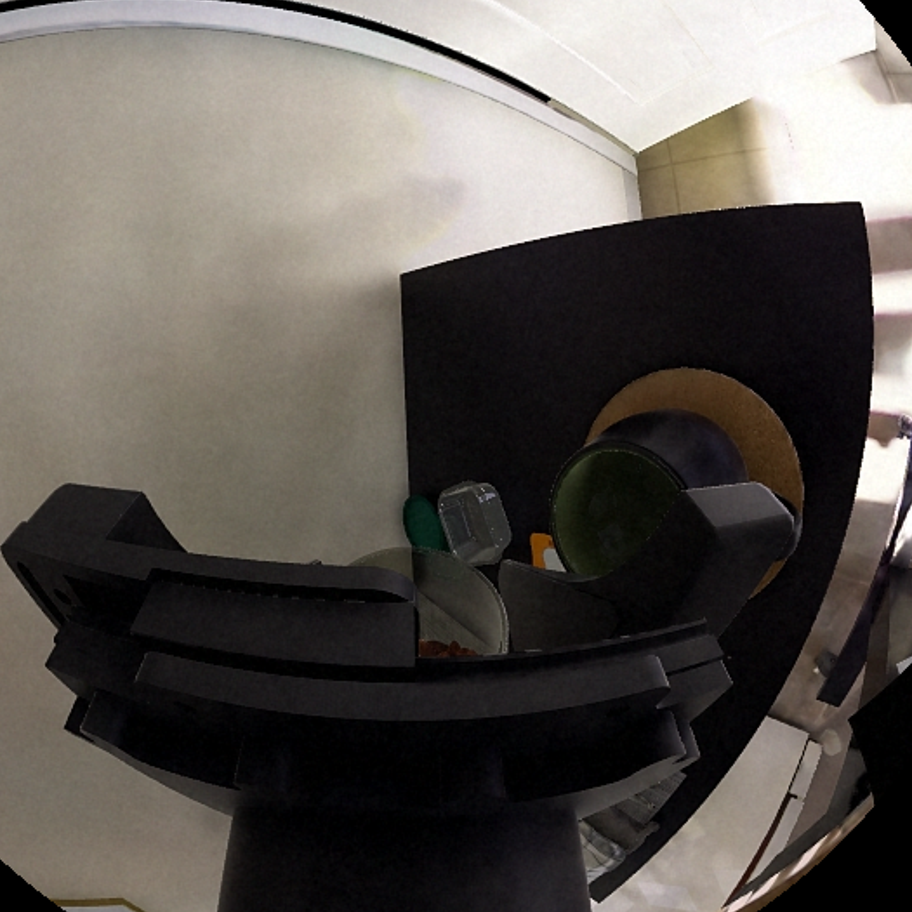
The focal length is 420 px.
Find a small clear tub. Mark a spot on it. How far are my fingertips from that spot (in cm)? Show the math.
Where the fingertips would meet: at (408, 571), depth ≈ 15.5 cm
Small clear tub: at (476, 532), depth ≈ 45.7 cm
Forward = object depth − fingertip depth = 45.7 − 15.5 = 30.2 cm
Right of the fingertips ≈ 7.5 cm
Down from the fingertips ≈ 7.4 cm
Straight-line distance = √(forward² + right² + down²) = √(30.2² + 7.5² + 7.4²) = 32.0 cm
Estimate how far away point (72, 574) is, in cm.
3.7
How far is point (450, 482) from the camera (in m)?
0.49
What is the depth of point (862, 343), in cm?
13.5
